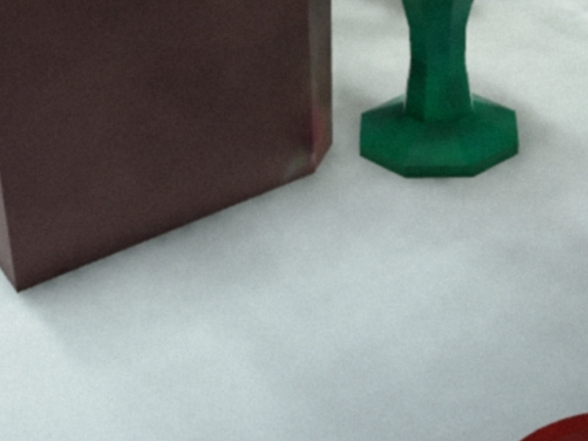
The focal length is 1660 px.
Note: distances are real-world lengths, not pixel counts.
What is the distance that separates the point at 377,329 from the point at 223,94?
22.0 cm

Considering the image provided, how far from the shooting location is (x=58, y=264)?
1.199 m

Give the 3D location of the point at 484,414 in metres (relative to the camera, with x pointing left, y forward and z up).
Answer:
(-0.120, 1.040, -0.122)

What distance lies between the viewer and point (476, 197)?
1269 mm

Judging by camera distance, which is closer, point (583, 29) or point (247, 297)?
point (247, 297)

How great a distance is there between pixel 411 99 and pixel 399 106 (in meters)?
0.029

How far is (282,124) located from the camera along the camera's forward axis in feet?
4.167

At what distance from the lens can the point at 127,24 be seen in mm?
1138

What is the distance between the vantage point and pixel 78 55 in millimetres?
1125

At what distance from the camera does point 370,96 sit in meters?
1.423

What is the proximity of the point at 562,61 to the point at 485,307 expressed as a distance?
0.393 metres

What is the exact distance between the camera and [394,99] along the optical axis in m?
1.382

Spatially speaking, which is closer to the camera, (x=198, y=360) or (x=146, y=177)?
(x=198, y=360)

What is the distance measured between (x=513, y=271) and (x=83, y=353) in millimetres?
308

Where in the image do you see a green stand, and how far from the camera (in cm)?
(426,116), 131.1 cm

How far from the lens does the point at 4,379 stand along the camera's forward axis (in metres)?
1.100

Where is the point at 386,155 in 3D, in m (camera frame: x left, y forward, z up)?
(-0.073, 1.309, 0.051)

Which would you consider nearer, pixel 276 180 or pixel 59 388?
pixel 59 388
